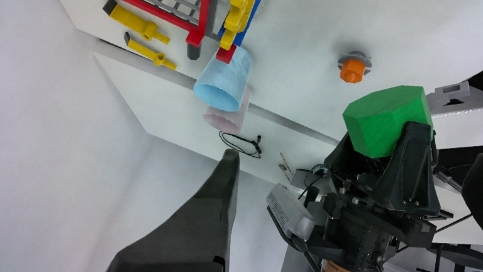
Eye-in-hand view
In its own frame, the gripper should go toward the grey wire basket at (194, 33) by 10.2 cm left and 1.0 cm up.
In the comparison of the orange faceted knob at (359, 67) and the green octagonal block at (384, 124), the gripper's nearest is the green octagonal block.
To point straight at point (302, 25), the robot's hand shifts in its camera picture up.
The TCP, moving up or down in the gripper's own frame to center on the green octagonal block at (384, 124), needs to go 4.1 cm down.
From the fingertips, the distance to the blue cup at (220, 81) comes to 31.7 cm.
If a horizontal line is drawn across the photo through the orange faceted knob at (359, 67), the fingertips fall below it.
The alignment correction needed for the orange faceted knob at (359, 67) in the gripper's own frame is 9.2 cm right and 3.0 cm down.
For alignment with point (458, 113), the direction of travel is right.
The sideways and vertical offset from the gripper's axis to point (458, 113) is 27.5 cm right and 11.6 cm down.
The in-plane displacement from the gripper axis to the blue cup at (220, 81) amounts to 7.9 cm left and 6.3 cm down.
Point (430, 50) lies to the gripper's right.
